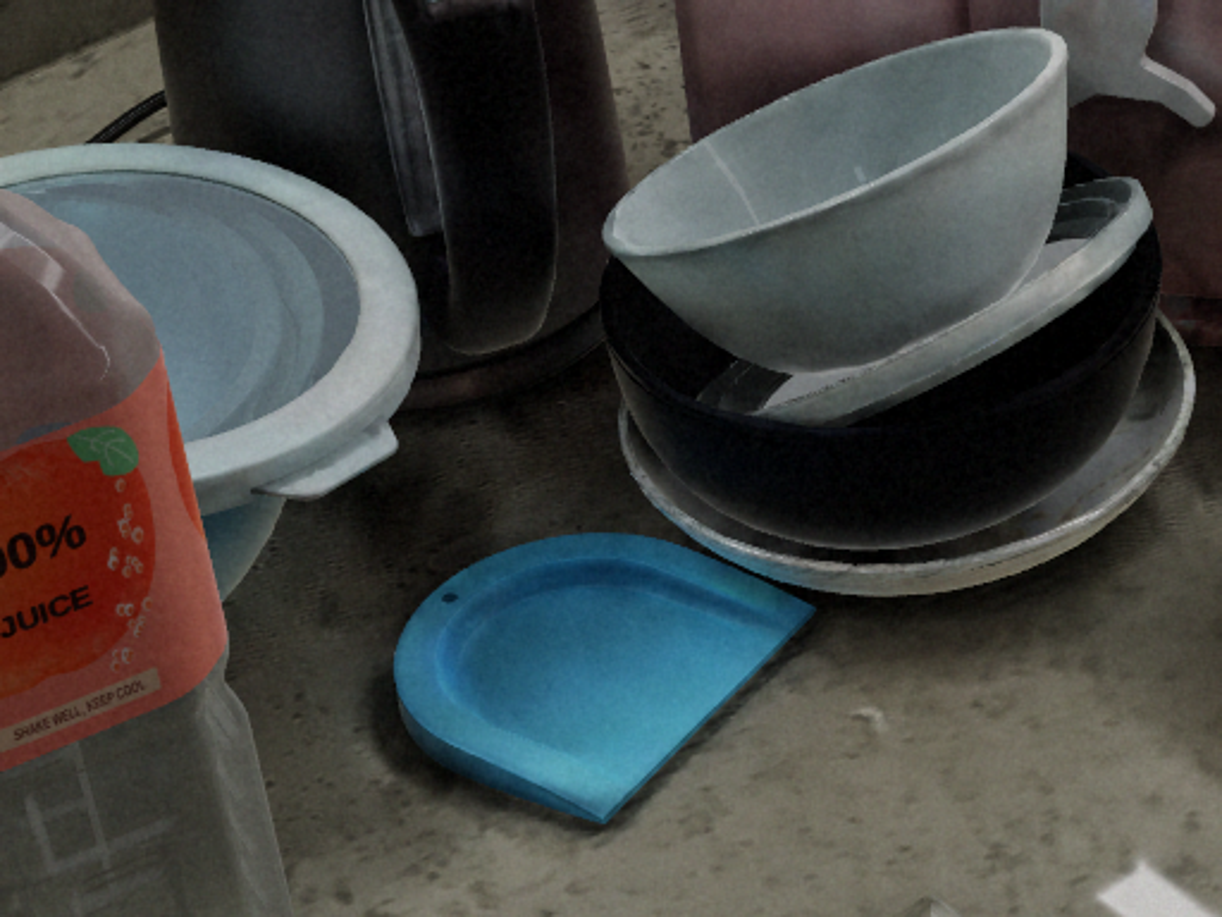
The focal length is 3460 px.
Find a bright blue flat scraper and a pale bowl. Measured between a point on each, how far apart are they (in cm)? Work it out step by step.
Bright blue flat scraper: pixel (574, 645), depth ≈ 103.2 cm
Pale bowl: pixel (891, 158), depth ≈ 109.7 cm
Offset in the image plane ≈ 18.1 cm
Depth offset = 109.7 - 103.2 = 6.5 cm
Distance = √(offset in the image plane² + depth offset²) = √(18.1² + 6.5²) = 19.2 cm
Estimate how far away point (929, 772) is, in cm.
97.6
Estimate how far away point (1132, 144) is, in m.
1.107
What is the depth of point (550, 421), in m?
1.135
